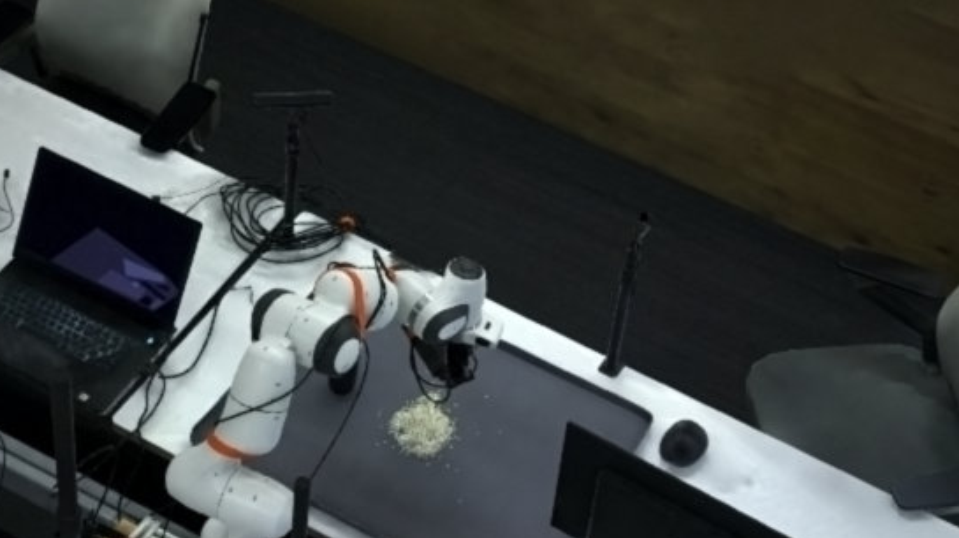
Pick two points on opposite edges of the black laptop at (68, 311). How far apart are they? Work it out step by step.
True size ≈ 45.5 cm
Endpoints: (33, 381), (131, 190)
Apparent size = sqrt((131 - 33)^2 + (381 - 190)^2) = 215 px
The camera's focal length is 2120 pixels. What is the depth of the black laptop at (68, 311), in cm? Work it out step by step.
Distance = focal length * true size / apparent size = 2120 * 45.5 / 215 = 448.7 cm
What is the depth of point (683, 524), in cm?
391.0
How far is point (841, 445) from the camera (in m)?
4.86
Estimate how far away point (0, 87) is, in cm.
504.7
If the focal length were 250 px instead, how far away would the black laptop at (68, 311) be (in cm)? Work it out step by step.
Distance = focal length * true size / apparent size = 250 * 45.5 / 215 = 52.9 cm
